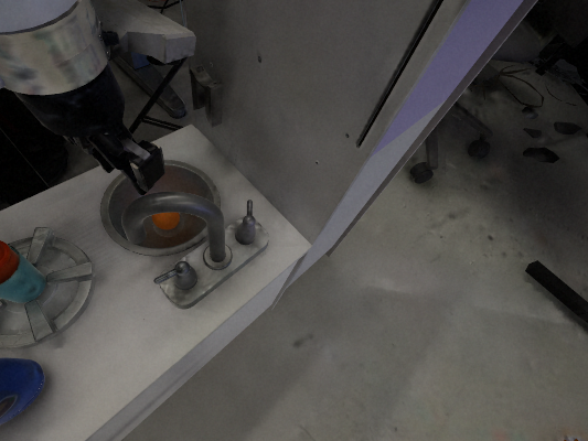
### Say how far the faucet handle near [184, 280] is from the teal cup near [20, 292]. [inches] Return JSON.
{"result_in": 6.4}

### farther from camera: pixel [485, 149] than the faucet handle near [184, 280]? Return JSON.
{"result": true}

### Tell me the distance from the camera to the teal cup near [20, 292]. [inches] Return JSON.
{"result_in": 12.6}

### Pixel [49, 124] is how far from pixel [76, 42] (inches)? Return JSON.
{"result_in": 3.4}

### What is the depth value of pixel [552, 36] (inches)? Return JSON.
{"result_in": 39.3}

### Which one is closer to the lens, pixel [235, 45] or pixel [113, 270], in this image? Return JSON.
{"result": "pixel [235, 45]"}

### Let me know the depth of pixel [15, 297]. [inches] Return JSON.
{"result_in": 12.7}

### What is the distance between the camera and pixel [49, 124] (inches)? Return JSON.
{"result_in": 10.2}

